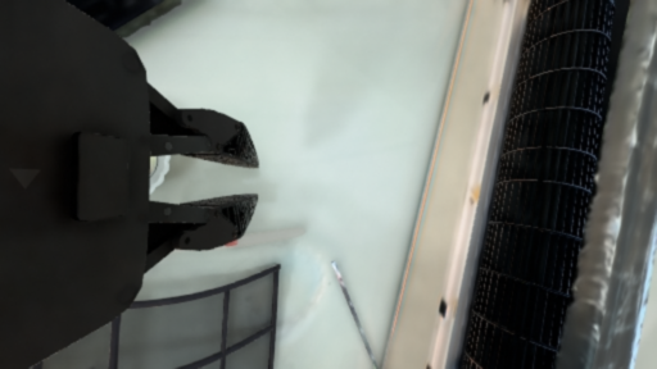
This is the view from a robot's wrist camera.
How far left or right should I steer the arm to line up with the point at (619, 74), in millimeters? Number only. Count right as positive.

351

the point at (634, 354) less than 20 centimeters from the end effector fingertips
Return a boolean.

false

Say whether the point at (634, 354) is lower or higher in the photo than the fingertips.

lower

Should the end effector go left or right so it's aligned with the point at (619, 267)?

right

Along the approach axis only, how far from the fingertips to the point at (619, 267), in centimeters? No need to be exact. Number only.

3

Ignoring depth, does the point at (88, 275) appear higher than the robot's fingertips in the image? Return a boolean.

false

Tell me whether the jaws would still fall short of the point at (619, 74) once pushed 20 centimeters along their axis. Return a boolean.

false

